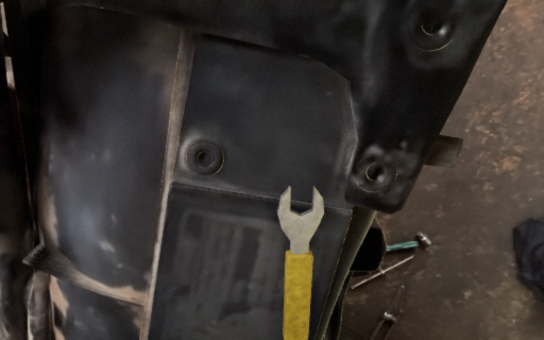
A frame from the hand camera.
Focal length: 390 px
Compare the depth of pixel column 392, row 137 and the small spanner at column 300, row 283. Which is farther?
Answer: small spanner at column 300, row 283
Is the camera more than 10 cm away from pixel column 61, row 241? (Y/N)
Answer: Y
Distance from camera to pixel column 193, row 249 minus distance to pixel column 386, row 120: what is it, in cm? Just the number.
Answer: 3.1
For the log: distance between the small spanner at column 300, row 283 and pixel column 392, row 137, in cm? Just the number.
Answer: 7.8
farther from camera: pixel column 44, row 105 or pixel column 521, row 265?
Answer: pixel column 521, row 265
Where along the depth axis is pixel column 279, row 327, counting from the camera, in cm? Just the number.
Answer: 19.2
